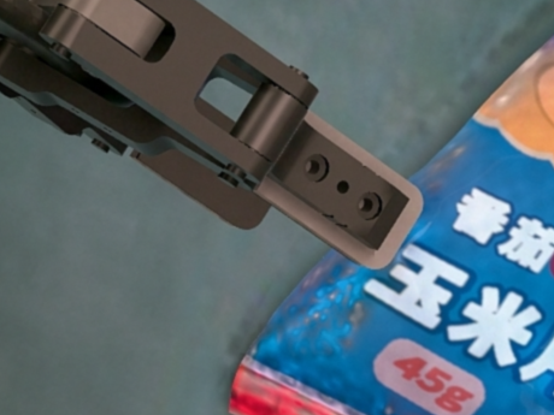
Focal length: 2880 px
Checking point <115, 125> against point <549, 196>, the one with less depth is point <115, 125>.
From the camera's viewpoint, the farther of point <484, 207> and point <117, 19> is point <484, 207>.
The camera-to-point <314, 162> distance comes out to 26 inches.
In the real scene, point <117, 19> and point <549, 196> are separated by 8 inches, point to point.
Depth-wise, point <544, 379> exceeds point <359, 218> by 4 inches.
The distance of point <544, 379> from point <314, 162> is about 5 inches.
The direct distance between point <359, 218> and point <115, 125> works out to 2 inches.
